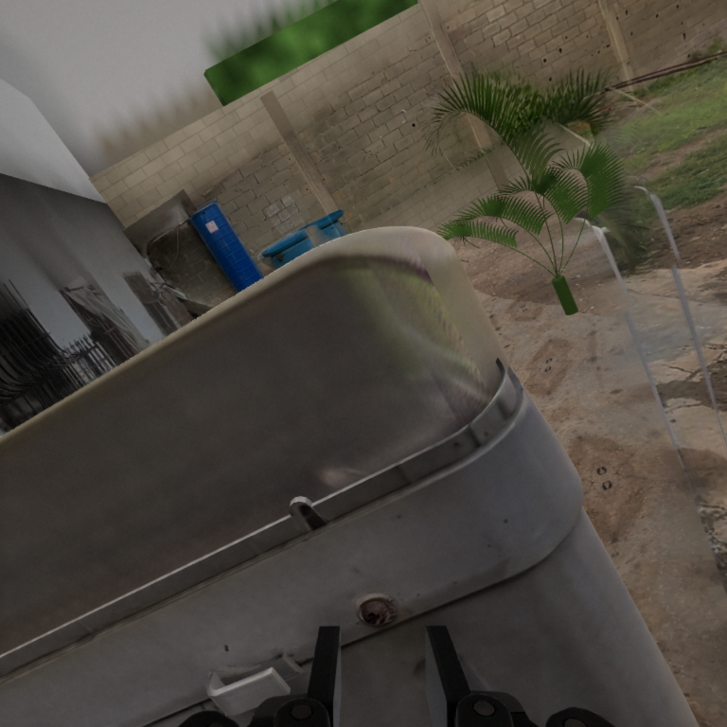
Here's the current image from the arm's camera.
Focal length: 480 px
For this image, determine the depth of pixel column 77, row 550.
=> Approximately 0.171 meters.
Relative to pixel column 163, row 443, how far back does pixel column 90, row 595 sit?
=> Approximately 0.029 meters.
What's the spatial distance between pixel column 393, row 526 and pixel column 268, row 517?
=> Approximately 0.047 meters.
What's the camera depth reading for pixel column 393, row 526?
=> Approximately 0.147 meters.
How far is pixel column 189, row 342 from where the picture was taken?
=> Approximately 0.138 meters.
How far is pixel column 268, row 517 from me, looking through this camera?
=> Approximately 0.166 meters.
